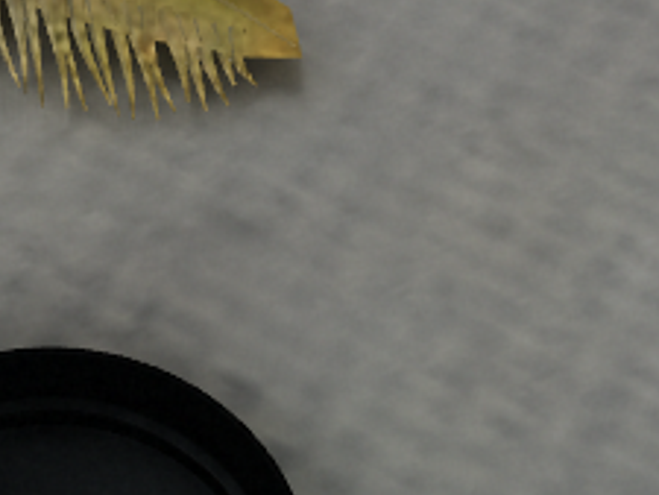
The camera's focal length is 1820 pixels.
The camera is separated from the surface at column 74, row 434 by 31 centimeters.
The depth at the surface at column 200, row 440 is 30 centimeters.
Looking through the camera, the surface at column 60, row 417 is about 30 centimeters away.
The camera sees the surface at column 36, row 30 at a depth of 35 centimeters.
Of the two, the surface at column 33, row 423 and the surface at column 188, row 24, the farther is the surface at column 188, row 24.
